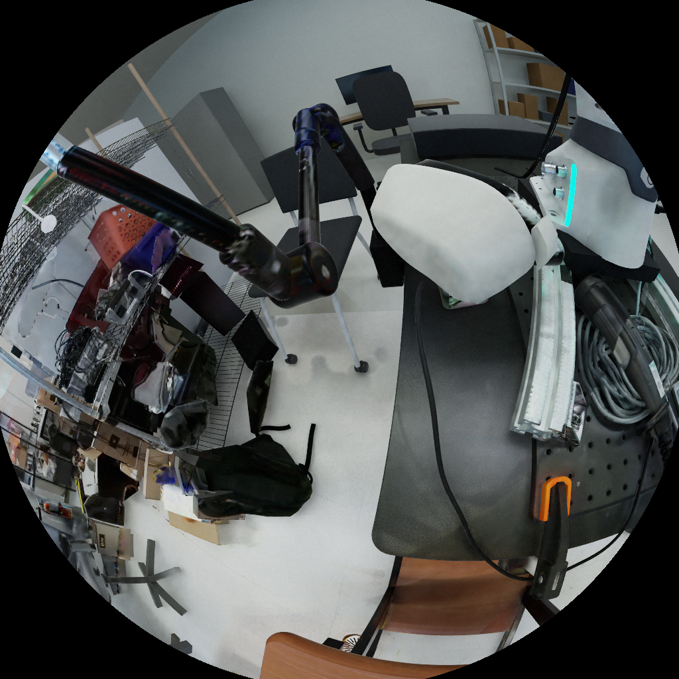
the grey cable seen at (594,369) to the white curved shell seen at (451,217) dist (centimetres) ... 19.1
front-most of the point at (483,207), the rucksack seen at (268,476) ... point at (483,207)
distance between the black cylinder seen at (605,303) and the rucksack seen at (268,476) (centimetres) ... 103.4
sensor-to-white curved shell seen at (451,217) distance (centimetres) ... 13.5
